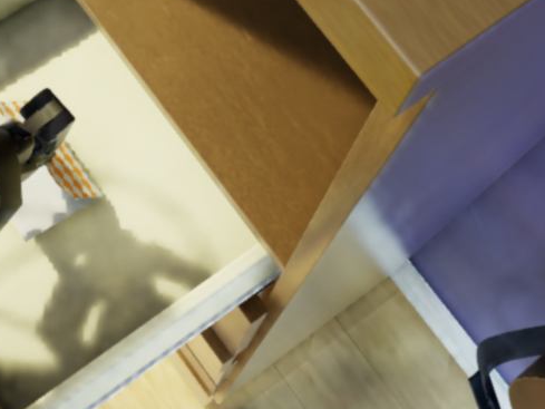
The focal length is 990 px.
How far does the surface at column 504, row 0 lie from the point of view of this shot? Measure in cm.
~27.3 cm
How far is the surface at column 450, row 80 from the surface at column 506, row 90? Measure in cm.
~13.8 cm
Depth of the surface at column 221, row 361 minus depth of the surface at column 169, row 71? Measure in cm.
~32.0 cm
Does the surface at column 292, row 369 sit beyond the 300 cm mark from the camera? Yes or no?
no
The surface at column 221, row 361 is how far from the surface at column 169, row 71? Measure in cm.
~40.4 cm
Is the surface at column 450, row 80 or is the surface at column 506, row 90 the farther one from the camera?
the surface at column 506, row 90
